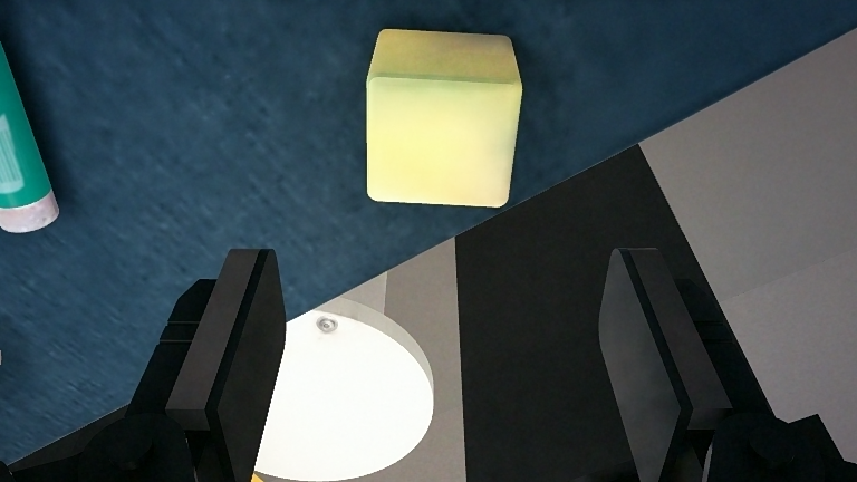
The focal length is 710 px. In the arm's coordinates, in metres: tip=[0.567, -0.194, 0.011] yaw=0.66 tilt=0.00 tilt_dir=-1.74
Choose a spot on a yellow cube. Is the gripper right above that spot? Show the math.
Yellow cube: at (435, 142)
Going straight down, the gripper lands at: (439, 145)
Gap right in the picture ≈ -0.001 m
Gap up in the picture ≈ 0.001 m
Picture right, in the arm's axes = (cos(yaw), sin(yaw)) = (cos(0.66), sin(0.66)) = (0.790, 0.613)
Picture up, in the arm's axes = (-sin(yaw), cos(yaw)) = (-0.613, 0.790)
Move = gap right * picture right + gap up * picture up = -0.001 * (0.790, 0.613) + 0.001 * (-0.613, 0.790) = (-0.001, 0.000) m
New position = tip + move = (0.567, -0.194) + (-0.001, 0.000) = (0.566, -0.194) m
Length of the move = sqrt((-0.001)^2 + 0.000^2) = 0.001 m
Lined up (within 0.02 m)? 0.001 < 0.02, so yes
